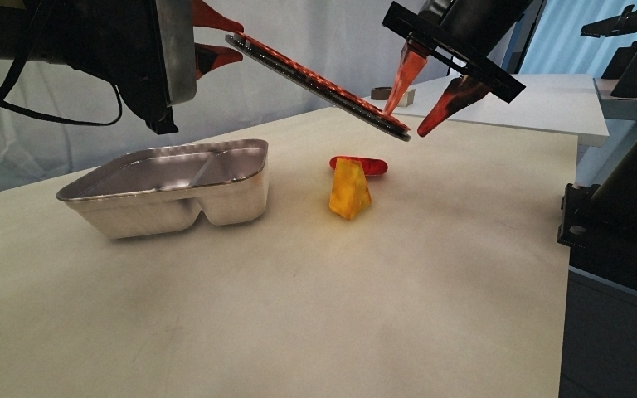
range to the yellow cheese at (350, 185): 10 inches
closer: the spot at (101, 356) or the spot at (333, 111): the spot at (101, 356)
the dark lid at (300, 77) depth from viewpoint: 8 inches
